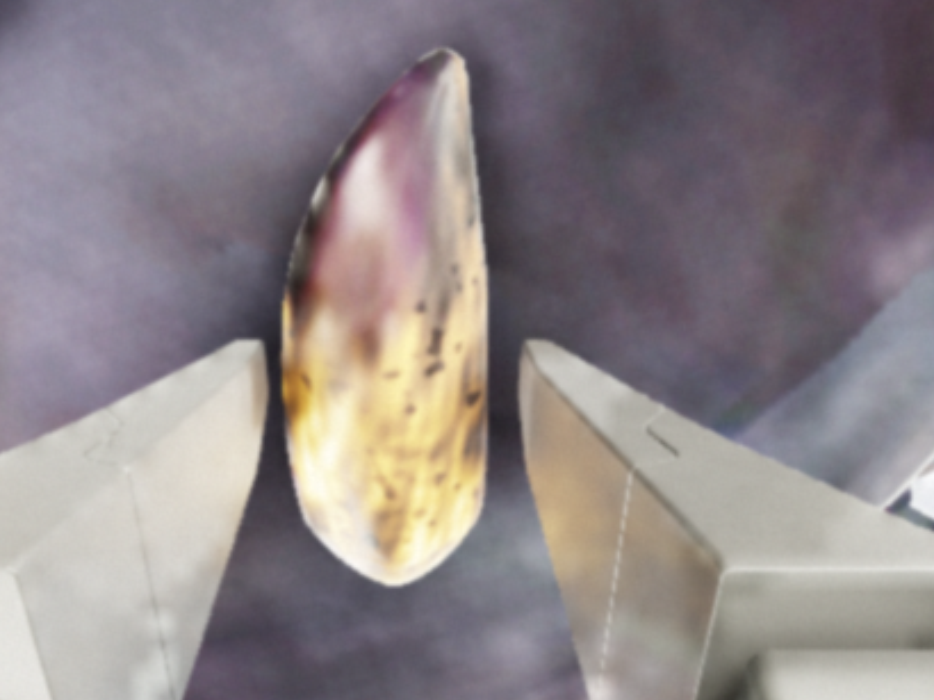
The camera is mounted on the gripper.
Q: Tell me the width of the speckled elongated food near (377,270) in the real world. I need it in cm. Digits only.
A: 2.8
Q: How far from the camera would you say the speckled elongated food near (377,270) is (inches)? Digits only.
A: 4.9
